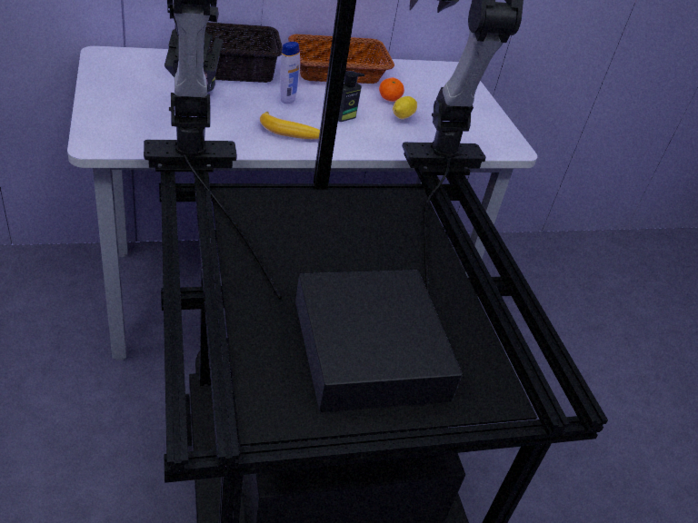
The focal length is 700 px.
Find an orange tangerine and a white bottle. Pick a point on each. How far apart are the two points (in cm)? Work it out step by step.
Orange tangerine: pixel (393, 91), depth ~ 198.1 cm
White bottle: pixel (288, 68), depth ~ 184.7 cm
Gap across the image ~ 28.8 cm
Depth gap = 198.1 - 184.7 = 13.4 cm
Total distance = sqrt(gap across the image**2 + depth gap**2) = sqrt(28.8**2 + 13.4**2) = 31.8 cm
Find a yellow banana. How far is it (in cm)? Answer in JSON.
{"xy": [286, 131], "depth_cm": 176.4}
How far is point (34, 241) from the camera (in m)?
2.418
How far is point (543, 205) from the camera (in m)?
2.842
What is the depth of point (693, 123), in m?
2.733
